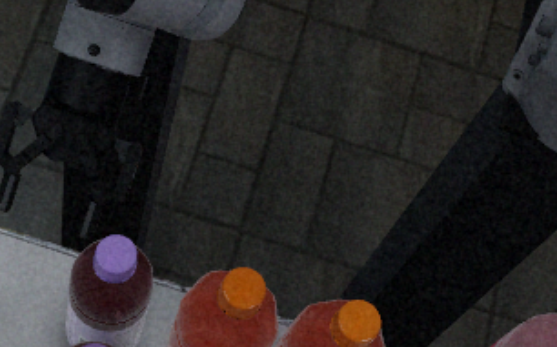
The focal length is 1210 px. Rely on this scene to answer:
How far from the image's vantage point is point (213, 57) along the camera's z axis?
2904mm

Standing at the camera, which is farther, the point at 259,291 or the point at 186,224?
the point at 186,224

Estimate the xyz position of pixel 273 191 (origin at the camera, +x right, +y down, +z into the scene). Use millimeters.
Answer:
(-11, 42, 2793)

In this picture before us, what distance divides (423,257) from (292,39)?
1.200 metres

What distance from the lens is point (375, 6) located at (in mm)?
3042

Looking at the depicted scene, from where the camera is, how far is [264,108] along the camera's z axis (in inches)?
113.15

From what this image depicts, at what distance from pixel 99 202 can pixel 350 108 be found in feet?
5.896

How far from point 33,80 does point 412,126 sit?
90.6 centimetres

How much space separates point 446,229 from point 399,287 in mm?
272

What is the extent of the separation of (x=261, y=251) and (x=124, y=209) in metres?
0.747

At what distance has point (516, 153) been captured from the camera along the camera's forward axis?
151.1 cm

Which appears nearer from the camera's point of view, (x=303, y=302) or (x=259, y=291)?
(x=259, y=291)

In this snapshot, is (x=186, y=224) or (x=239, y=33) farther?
(x=239, y=33)

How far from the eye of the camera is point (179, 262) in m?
2.685

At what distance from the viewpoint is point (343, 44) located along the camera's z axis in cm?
298.1

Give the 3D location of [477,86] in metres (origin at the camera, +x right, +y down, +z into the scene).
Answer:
(0.491, -0.216, 3.002)

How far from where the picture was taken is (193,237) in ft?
8.906

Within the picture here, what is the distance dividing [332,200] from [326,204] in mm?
16

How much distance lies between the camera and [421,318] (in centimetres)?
210.6

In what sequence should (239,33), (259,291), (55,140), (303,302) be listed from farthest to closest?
(239,33)
(303,302)
(55,140)
(259,291)

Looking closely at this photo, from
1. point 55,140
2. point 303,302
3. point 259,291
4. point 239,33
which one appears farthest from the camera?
point 239,33

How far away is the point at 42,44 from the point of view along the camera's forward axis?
283.6cm

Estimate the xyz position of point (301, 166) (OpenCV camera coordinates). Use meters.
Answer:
(0.053, -0.017, 2.831)
